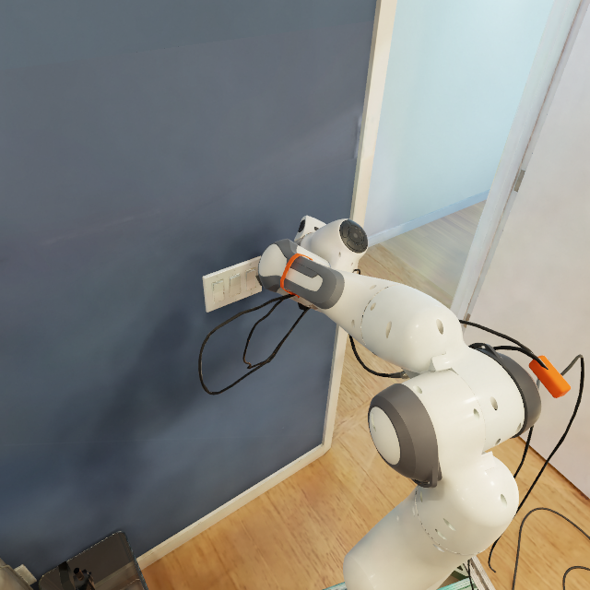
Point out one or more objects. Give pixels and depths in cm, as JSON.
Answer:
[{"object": "wall light switch", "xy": [206, 278], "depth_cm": 112.9}]

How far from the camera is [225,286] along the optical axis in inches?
46.38

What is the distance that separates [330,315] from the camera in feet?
2.347

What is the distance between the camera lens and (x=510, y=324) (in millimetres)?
2021

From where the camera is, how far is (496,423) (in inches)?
21.52

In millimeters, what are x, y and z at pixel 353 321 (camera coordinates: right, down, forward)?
(84, 38, 684)

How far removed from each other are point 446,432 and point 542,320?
1.577 metres

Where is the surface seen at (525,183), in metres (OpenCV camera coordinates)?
(0.842, -0.407, 1.738)

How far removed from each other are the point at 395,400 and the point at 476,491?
141mm

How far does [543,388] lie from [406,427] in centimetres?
175.1

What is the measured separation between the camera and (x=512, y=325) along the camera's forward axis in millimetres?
2014

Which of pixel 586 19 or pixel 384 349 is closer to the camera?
pixel 384 349

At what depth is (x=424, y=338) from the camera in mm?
575

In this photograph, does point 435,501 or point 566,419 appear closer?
point 435,501

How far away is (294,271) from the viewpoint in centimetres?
78.4

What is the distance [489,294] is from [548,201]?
499 millimetres

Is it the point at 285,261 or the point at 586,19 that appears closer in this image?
the point at 285,261

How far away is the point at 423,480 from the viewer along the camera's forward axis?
551mm
